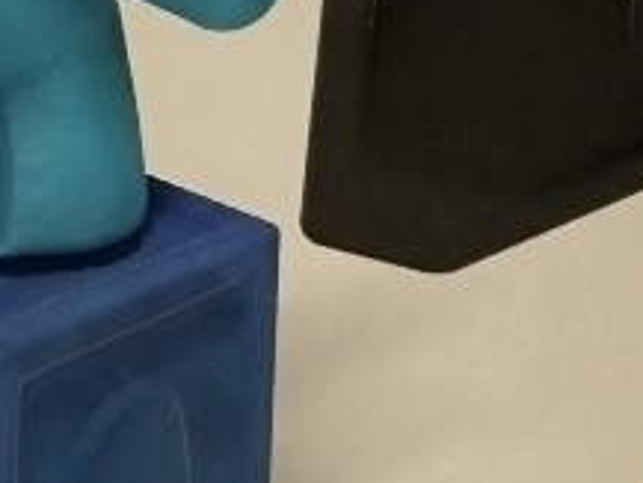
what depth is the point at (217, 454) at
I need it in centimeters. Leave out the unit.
66.9
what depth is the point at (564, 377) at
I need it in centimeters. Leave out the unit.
74.9
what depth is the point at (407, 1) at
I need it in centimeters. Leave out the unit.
38.9
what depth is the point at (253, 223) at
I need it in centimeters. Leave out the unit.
66.2
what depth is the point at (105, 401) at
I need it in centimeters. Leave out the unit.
64.7
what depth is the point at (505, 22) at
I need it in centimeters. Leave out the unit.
38.8
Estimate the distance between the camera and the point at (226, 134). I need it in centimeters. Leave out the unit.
82.3
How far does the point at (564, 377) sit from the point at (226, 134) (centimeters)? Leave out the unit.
9.6
